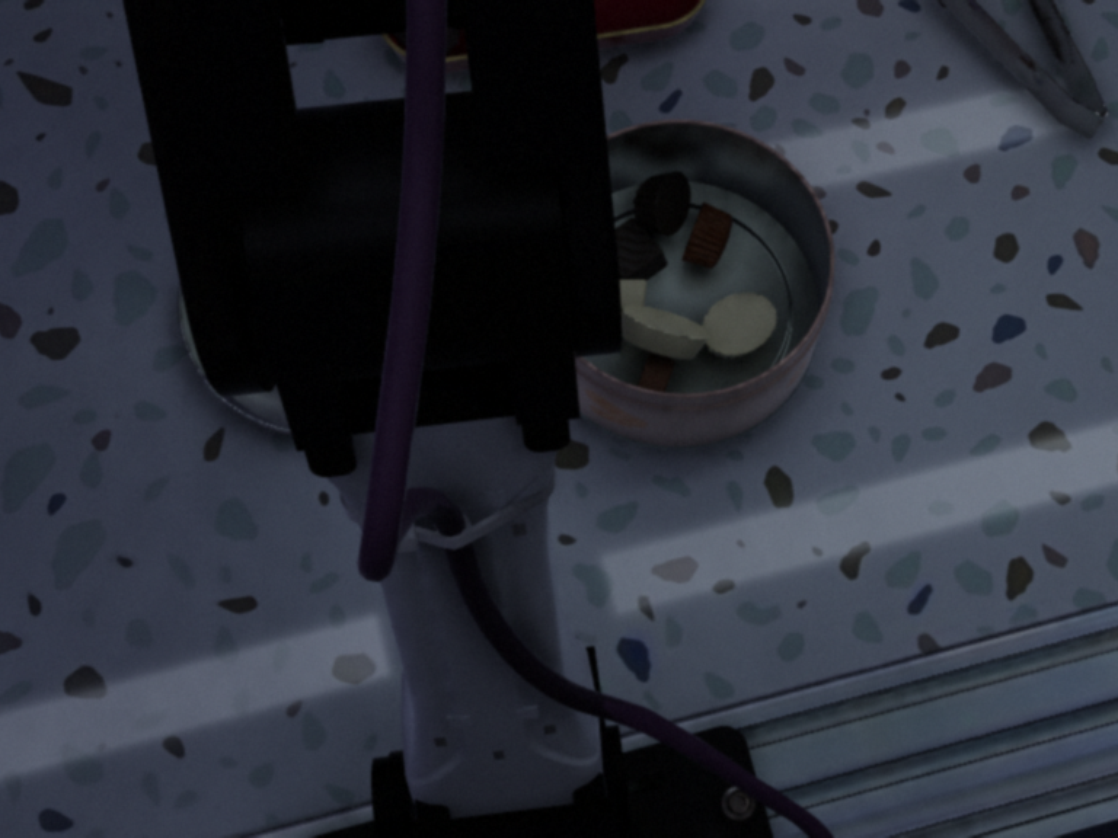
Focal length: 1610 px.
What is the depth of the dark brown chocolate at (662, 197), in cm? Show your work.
Physical size: about 2.8 cm
Edges: (662, 174), (662, 234)
Apparent size = 234 - 174 = 60 px
Depth = focal length * physical size / apparent size = 1610 * 2.8 / 60 = 75.1 cm
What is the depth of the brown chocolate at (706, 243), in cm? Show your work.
Physical size: about 2.9 cm
Edges: (698, 266), (719, 209)
Apparent size = sqrt((719 - 698)^2 + (266 - 209)^2) = 61 px
Depth = focal length * physical size / apparent size = 1610 * 2.9 / 61 = 76.5 cm
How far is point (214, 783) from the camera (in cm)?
68.5
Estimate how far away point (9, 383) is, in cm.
74.2
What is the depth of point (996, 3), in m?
0.823
